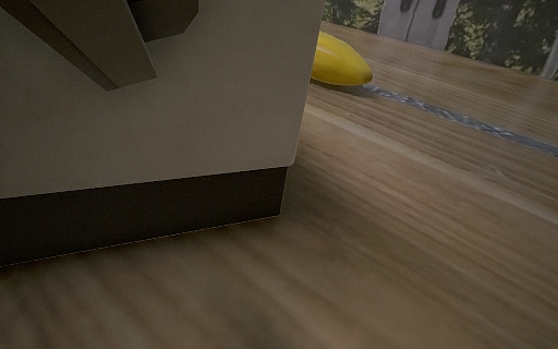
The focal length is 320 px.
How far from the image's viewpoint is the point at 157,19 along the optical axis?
36mm

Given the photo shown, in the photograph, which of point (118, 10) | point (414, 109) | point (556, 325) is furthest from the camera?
point (414, 109)

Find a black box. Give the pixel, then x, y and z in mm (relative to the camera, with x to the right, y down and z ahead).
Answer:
(34, 228), at (-59, 13, 78)

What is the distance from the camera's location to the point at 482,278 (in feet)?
0.326

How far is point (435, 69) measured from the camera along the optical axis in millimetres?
341

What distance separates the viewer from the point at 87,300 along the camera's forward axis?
3.02 inches

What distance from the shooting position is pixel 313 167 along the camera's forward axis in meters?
0.141

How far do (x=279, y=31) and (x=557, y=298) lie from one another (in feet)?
0.364

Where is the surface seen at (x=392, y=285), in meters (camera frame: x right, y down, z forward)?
(0.033, 0.032, 0.093)

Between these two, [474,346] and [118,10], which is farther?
[474,346]

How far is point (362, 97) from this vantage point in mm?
230

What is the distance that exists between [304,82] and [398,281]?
2.47 inches

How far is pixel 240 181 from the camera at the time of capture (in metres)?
0.095

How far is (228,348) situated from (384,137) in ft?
0.456

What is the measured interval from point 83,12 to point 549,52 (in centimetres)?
50.2

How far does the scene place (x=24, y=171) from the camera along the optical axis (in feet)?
0.224

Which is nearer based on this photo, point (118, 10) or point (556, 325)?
point (118, 10)

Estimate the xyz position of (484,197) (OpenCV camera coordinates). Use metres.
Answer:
(0.088, 0.010, 0.139)
